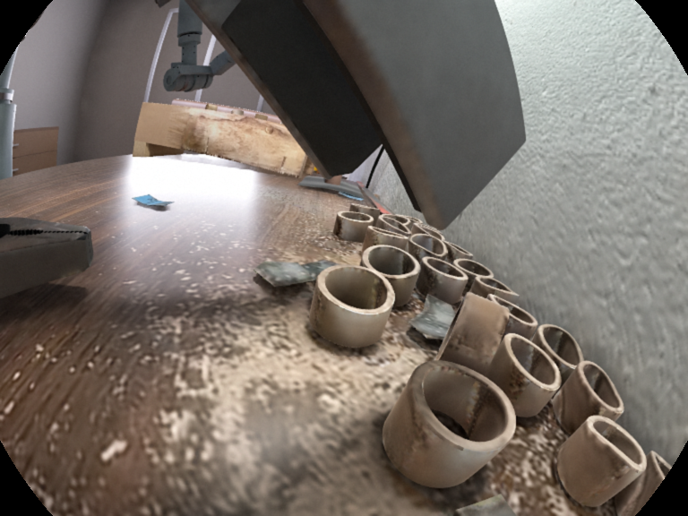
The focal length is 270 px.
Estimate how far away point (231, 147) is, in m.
0.34
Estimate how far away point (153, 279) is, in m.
0.07
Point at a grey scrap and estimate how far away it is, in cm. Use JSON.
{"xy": [440, 319], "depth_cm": 8.1}
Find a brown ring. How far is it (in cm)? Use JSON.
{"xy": [357, 293], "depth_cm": 7.7}
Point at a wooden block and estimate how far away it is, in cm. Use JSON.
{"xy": [192, 123], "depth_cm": 32.0}
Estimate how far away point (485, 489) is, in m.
0.03
